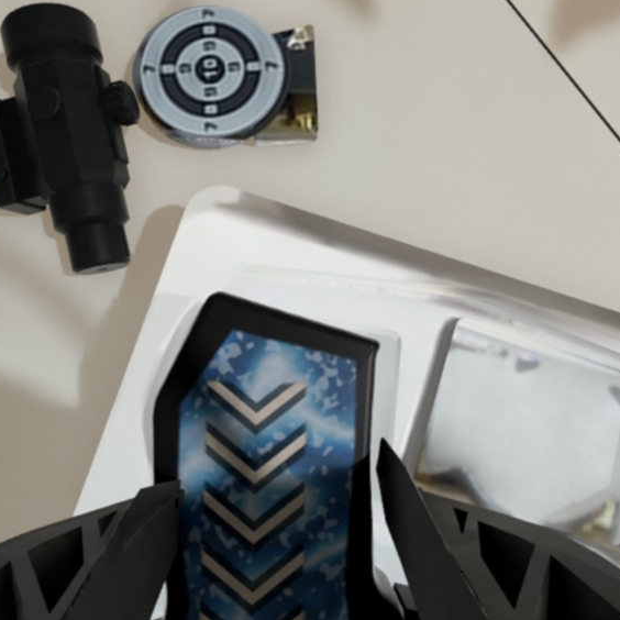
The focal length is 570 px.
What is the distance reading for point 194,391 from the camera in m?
0.108

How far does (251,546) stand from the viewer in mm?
107

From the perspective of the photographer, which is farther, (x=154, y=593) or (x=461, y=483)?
(x=461, y=483)

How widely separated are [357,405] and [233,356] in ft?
0.084

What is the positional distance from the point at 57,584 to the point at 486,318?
11.8 centimetres

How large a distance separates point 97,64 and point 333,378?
128mm

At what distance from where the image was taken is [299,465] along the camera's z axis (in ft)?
0.357

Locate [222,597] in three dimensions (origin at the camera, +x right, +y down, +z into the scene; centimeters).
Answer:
(-1.6, 5.3, 10.7)

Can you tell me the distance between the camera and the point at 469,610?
0.071 metres

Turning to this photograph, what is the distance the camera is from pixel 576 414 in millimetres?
166

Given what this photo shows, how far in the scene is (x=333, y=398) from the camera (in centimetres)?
11.0

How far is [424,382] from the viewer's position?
154 millimetres

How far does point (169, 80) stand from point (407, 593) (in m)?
0.155

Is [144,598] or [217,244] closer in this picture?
[144,598]

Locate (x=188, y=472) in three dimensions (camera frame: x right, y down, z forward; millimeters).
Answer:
(-23, 31, 108)

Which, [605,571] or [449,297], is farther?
[449,297]

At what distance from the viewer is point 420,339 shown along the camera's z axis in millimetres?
154

